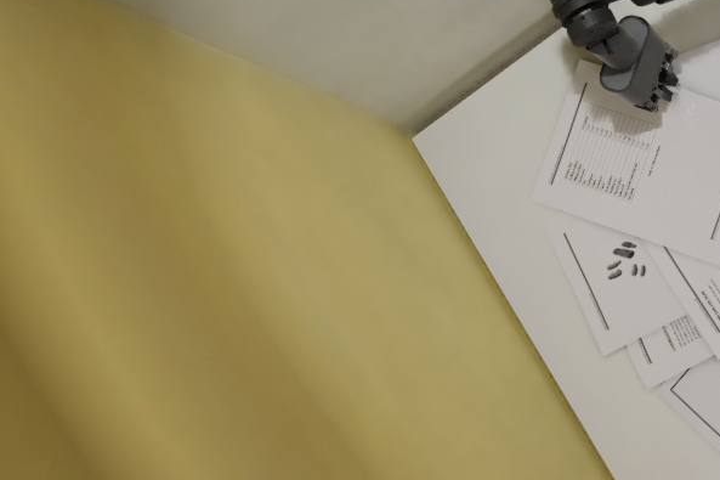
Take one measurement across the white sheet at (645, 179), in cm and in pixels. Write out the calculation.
Actual span ≈ 21.2 cm
Edge pixels: (627, 233), (679, 86)
Span in the image = sqrt((679 - 627)^2 + (233 - 86)^2) = 156 px
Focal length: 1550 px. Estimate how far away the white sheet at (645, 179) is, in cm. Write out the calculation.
Depth = focal length * actual span / span in the image = 1550 * 21.2 / 156 = 210.6 cm
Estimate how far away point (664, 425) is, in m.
2.10
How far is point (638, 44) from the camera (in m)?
1.91
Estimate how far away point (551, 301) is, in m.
2.17
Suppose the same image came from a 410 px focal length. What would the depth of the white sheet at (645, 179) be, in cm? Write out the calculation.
Depth = focal length * actual span / span in the image = 410 * 21.2 / 156 = 55.7 cm
